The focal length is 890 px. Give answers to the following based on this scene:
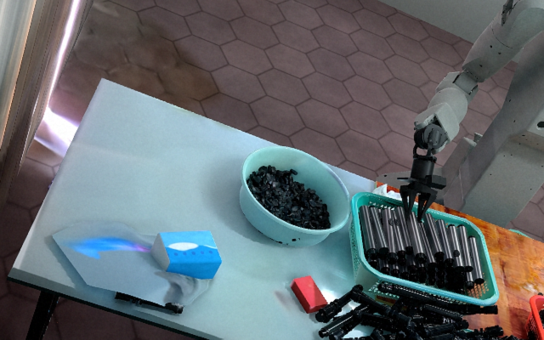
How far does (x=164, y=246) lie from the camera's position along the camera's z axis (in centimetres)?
199.4

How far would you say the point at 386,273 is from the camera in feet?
7.383

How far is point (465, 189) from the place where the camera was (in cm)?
272.7

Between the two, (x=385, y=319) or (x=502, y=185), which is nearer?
(x=385, y=319)

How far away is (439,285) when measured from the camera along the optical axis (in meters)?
2.333

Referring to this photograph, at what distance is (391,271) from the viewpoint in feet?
7.403

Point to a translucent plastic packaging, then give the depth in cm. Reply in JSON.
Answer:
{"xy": [127, 260], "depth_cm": 198.2}

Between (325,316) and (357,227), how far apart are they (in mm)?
260

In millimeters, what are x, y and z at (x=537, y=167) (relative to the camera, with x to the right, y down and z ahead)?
(780, -9, 2615)

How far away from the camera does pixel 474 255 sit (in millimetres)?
2341

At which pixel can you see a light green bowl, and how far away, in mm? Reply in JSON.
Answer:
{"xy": [255, 214], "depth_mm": 2225}

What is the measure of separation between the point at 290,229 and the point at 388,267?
27.2 cm

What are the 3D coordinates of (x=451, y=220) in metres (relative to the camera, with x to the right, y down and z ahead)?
(0.486, 0.137, 2.406)

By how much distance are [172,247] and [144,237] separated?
120mm

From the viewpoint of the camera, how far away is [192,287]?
6.586 feet

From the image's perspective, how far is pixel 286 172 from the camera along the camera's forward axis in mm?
2402

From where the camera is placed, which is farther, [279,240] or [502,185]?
[502,185]

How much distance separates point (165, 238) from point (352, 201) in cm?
53.7

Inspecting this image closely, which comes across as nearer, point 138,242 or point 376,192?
point 138,242

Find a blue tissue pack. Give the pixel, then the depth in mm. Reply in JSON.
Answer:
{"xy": [173, 249], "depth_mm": 1998}
